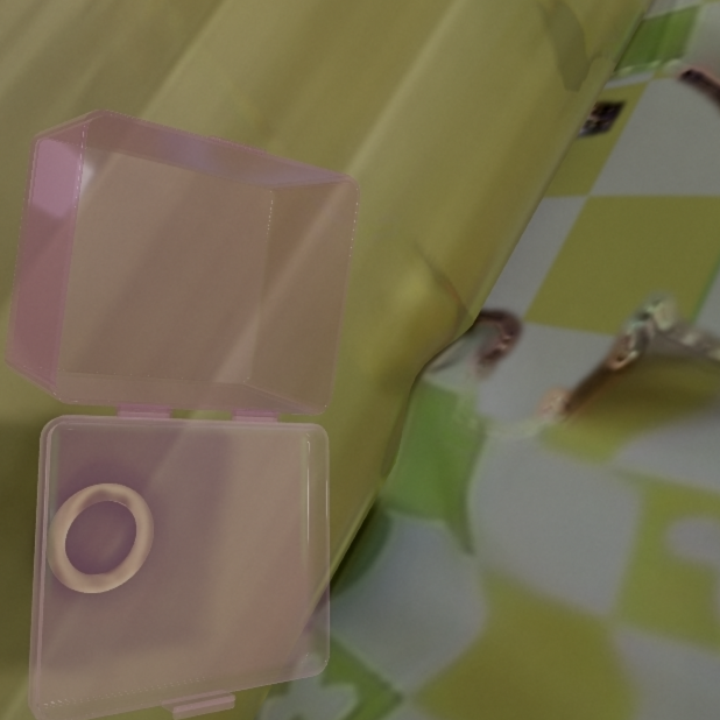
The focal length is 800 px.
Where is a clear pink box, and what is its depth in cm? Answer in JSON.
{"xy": [218, 280], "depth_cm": 30.4}
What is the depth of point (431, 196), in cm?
36.4
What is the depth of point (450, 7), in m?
0.36
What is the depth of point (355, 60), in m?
0.33
